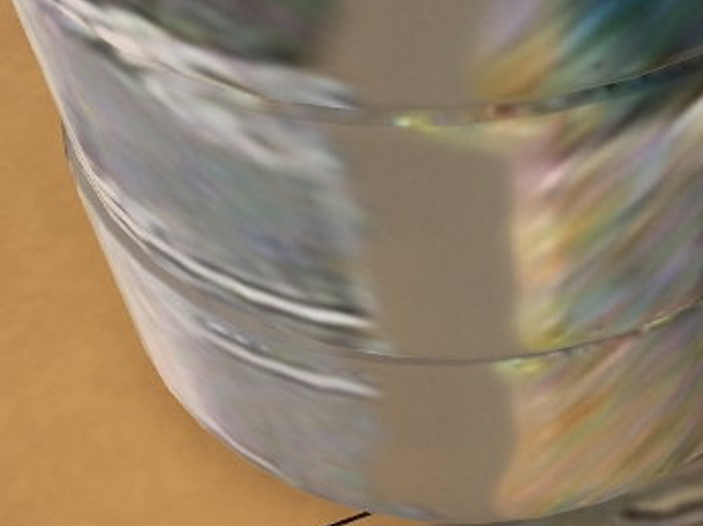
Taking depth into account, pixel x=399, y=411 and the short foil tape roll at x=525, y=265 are 4.0 cm apart.
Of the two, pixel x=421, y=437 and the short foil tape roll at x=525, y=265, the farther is pixel x=421, y=437.
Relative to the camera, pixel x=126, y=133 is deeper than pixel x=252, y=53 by 2.7 cm.
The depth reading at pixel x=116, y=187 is 20.7 cm.
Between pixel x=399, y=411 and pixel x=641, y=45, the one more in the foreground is pixel x=641, y=45.
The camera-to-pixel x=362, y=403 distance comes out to 21.4 cm.
